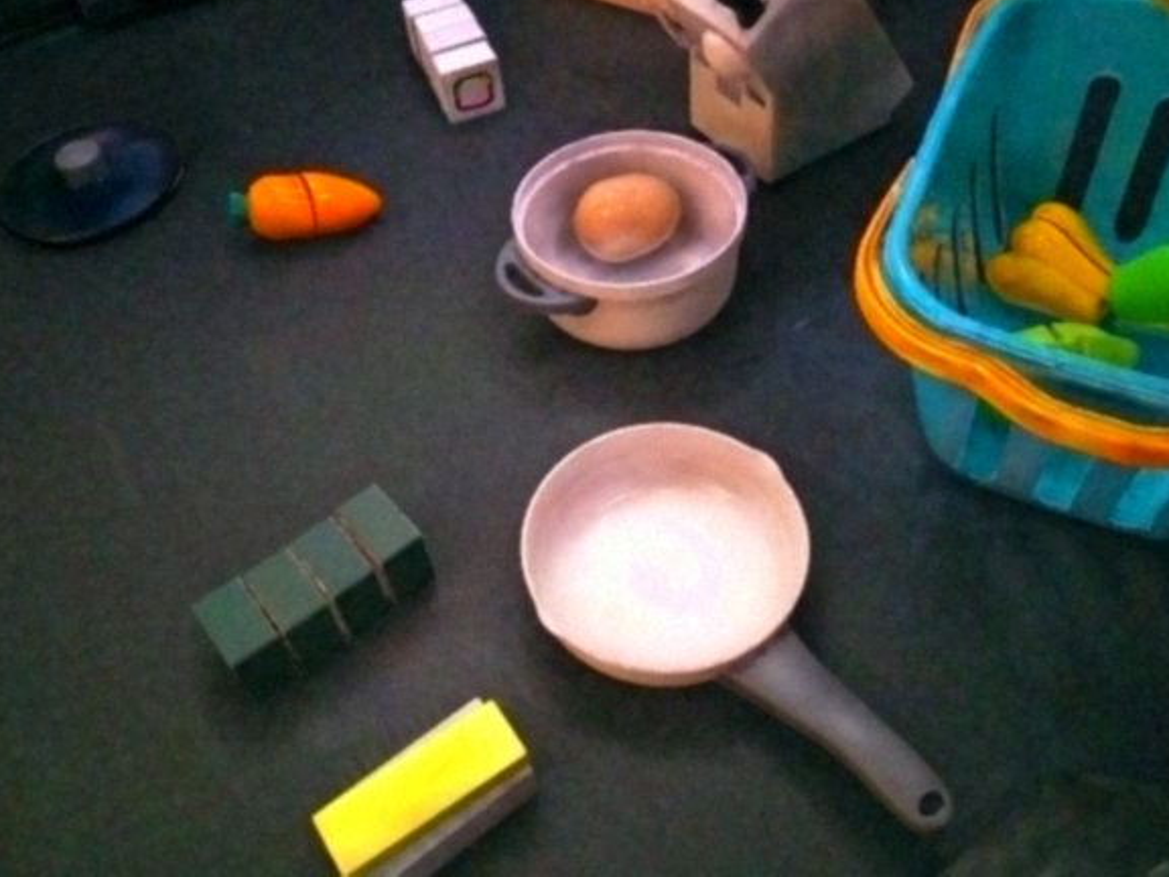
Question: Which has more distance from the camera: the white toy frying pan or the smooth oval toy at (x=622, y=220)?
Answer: smooth oval toy

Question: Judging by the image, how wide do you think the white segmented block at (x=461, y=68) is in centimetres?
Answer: 4.0

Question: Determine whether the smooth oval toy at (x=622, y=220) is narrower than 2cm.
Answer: no

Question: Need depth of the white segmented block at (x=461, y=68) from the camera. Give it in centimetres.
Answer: 67.1

